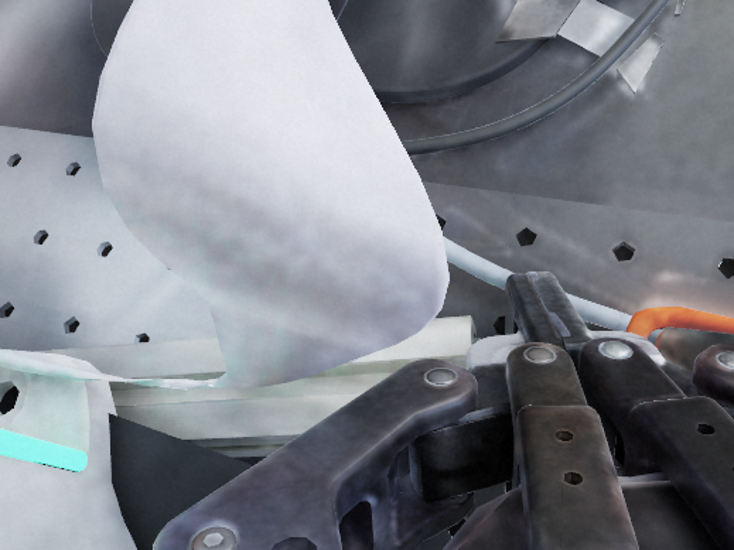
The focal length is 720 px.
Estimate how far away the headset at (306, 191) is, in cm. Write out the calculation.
Actual size ≈ 2.9 cm
Opposite edges: (99, 84), (446, 264)
Apparent size = √((446 − 99)² + (264 − 84)²) = 391 px
Depth = focal length × actual size ÷ apparent size = 720 × 2.9 ÷ 391 = 5.3 cm
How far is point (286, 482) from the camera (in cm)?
9.7
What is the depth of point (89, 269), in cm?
22.1
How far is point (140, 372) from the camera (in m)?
0.176
